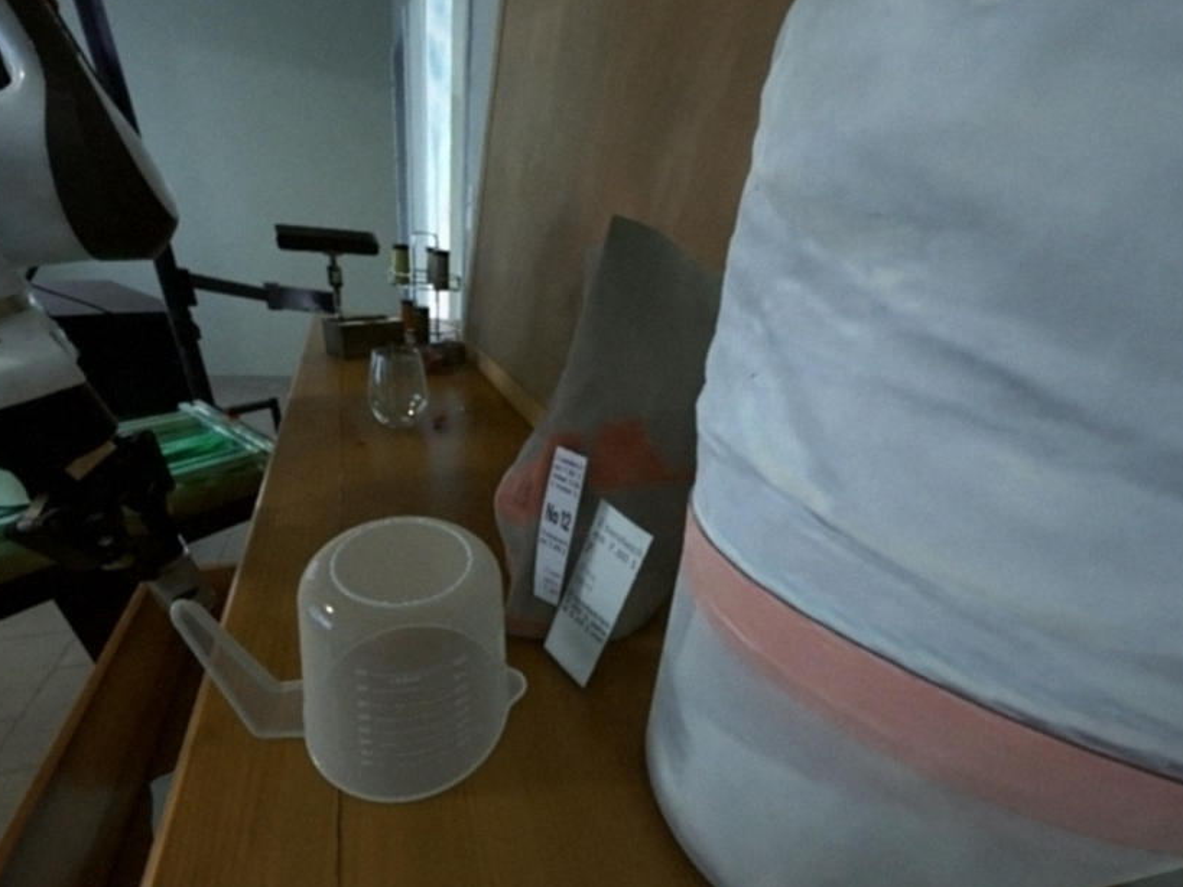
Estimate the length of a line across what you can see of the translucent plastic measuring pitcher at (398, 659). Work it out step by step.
Physical span ≈ 16.8 cm
Edge pixels: (244, 722), (504, 616)
Span in pixels = √((504 − 244)² + (722 − 616)²) = 281 px
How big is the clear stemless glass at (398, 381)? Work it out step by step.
Physical span ≈ 12.6 cm
Edge pixels: (398, 346), (398, 427)
Span in pixels = 427 − 346 = 81 px
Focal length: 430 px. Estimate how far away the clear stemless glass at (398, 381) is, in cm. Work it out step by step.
Distance from the camera = focal length × physical span ÷ span in pixels = 430 × 12.6 ÷ 81 = 66.9 cm
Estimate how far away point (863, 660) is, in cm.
11.7
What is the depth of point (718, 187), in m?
0.377
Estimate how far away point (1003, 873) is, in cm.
13.0
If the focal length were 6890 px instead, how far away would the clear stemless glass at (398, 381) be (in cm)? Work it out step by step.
Distance from the camera = focal length × physical span ÷ span in pixels = 6890 × 12.6 ÷ 81 = 1071.8 cm
